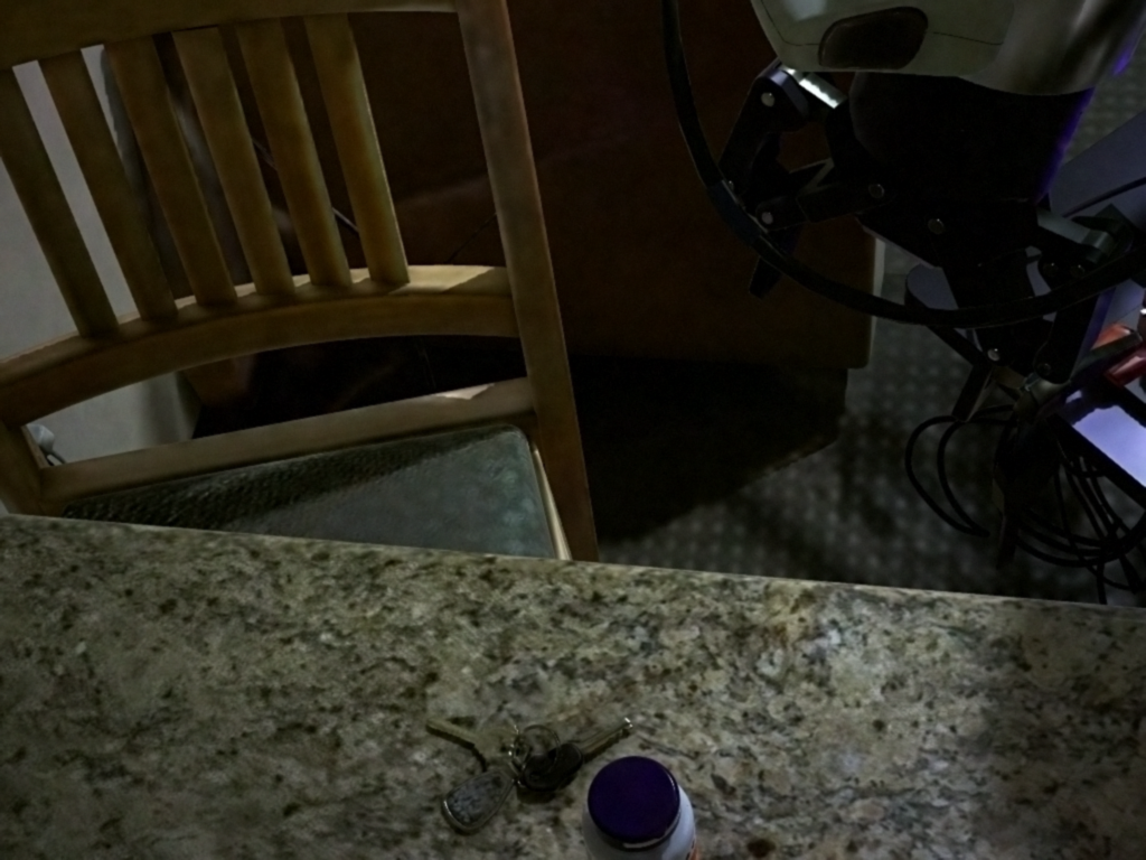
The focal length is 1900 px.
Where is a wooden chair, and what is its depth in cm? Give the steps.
Location: (421, 449)
Edge pixels: (55, 281), (554, 281)
Size in the image = 554 − 55 = 499 px
Actual size ≈ 37.3 cm
Distance from the camera = focal length × actual size / size in the image = 1900 × 37.3 / 499 = 142.0 cm
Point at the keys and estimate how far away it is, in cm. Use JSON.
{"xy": [481, 803], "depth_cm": 94.5}
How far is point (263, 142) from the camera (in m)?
1.986
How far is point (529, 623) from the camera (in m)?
1.007
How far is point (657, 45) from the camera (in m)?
1.799
